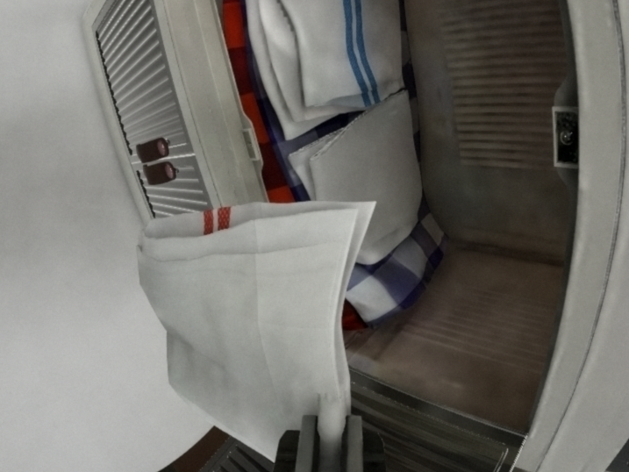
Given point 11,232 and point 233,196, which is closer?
point 233,196

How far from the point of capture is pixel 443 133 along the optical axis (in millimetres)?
418

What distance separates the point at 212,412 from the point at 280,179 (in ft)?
0.62

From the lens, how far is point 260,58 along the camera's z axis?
0.738ft

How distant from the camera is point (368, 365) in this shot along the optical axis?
331mm

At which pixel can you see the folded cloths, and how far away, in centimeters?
[356,73], 25.6 centimeters

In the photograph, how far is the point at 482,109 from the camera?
0.36 meters

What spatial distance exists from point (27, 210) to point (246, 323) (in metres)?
0.43

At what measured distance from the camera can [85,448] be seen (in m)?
0.43

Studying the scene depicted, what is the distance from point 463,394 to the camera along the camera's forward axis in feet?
0.87

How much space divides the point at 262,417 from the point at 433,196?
1.329 ft

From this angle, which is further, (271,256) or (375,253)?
(375,253)

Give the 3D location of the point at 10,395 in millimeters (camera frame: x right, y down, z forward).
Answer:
(-446, 227, 342)

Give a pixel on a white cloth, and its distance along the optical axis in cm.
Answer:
[285, 347], 11.7 cm

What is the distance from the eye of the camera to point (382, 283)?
13.74 inches

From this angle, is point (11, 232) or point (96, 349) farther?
point (96, 349)

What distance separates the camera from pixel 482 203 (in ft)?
1.39

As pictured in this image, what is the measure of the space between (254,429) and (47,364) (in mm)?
440

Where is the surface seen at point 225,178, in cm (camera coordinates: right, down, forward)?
(-6.7, -4.3, 25.8)
